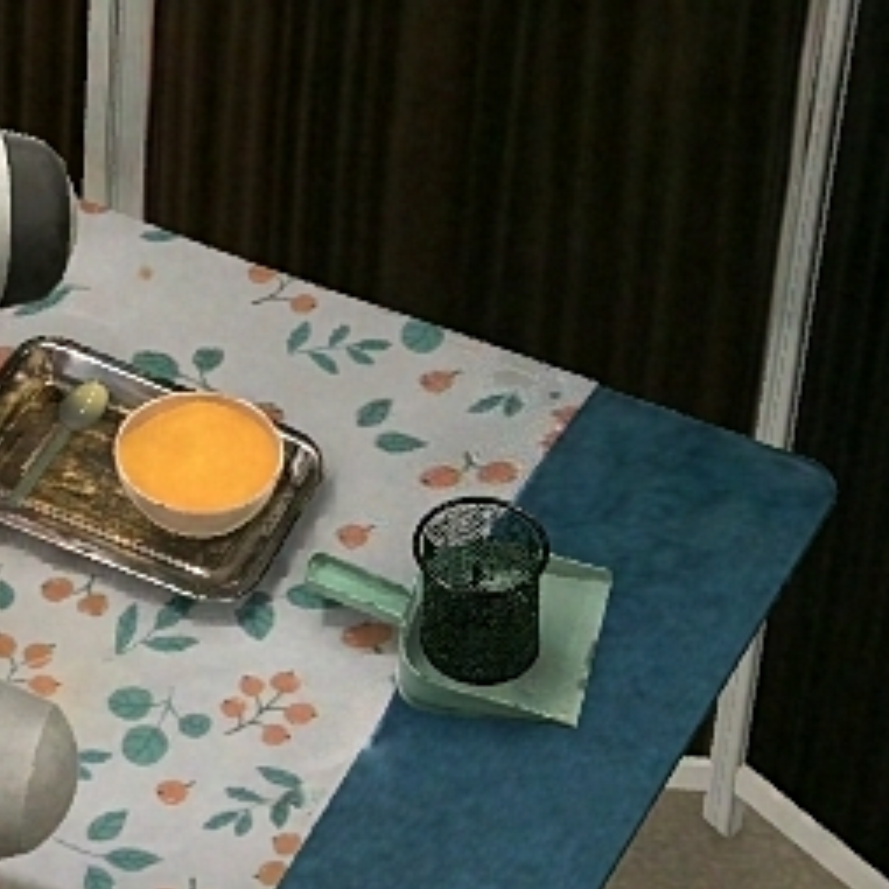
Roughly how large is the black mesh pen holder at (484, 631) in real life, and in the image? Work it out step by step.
Physical size ≈ 13.0 cm
Edges: (481, 497), (481, 685)
Size in the image = 685 − 497 = 188 px
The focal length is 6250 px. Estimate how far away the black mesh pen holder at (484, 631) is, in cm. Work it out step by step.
Distance from the camera = focal length × physical size ÷ size in the image = 6250 × 13.0 ÷ 188 = 432.2 cm
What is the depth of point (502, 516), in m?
4.294
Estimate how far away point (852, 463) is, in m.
4.793
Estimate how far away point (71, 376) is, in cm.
447.7
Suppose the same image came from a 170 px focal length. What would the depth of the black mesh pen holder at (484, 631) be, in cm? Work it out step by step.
Distance from the camera = focal length × physical size ÷ size in the image = 170 × 13.0 ÷ 188 = 11.8 cm
